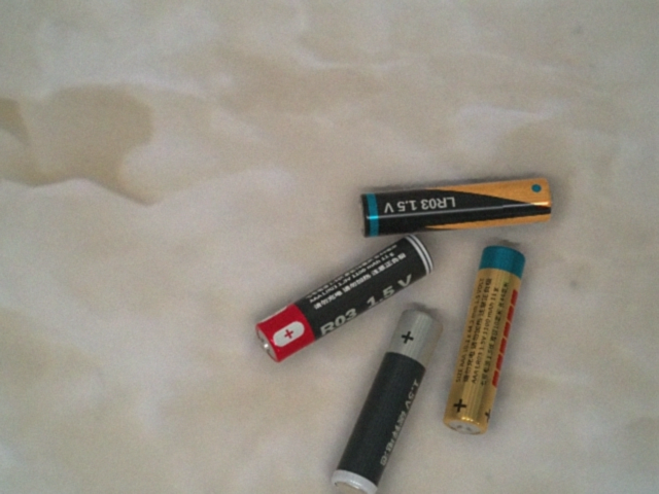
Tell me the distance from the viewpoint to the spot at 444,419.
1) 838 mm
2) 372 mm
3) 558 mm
3)

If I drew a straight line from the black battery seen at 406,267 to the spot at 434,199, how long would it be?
17 mm

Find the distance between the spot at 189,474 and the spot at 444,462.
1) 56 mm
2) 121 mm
1)

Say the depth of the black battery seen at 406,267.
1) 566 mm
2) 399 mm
1)

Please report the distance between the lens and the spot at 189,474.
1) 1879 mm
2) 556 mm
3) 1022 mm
2)

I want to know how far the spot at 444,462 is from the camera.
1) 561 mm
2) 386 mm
1)

